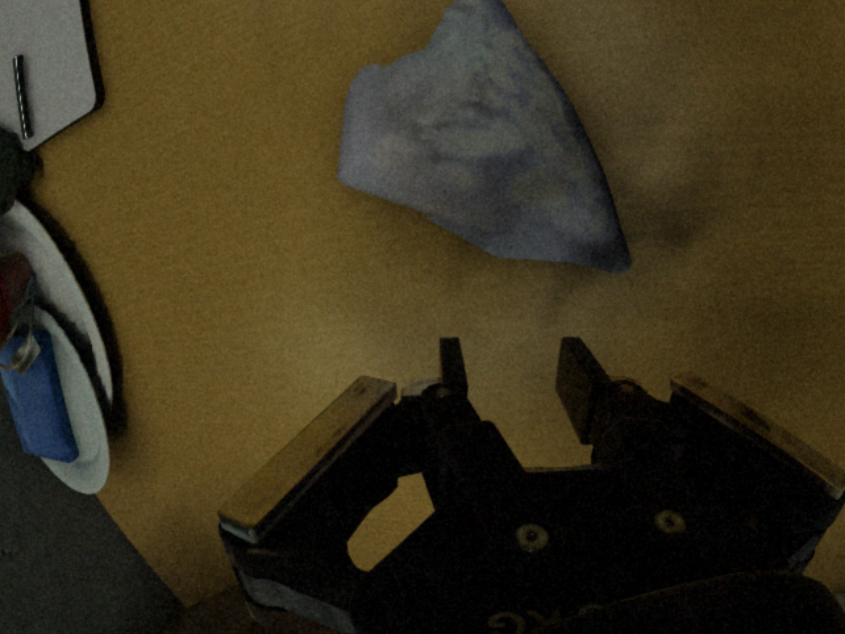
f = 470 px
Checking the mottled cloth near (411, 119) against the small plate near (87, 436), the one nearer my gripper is the mottled cloth.
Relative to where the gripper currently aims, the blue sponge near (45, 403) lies 13.6 in left and 4.0 in down.
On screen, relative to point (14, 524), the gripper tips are higher.
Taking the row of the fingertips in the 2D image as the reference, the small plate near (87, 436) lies below it.
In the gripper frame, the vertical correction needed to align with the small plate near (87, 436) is 5.2 in down.
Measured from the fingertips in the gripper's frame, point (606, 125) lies 1.5 in right, 3.4 in up and 1.0 in forward.
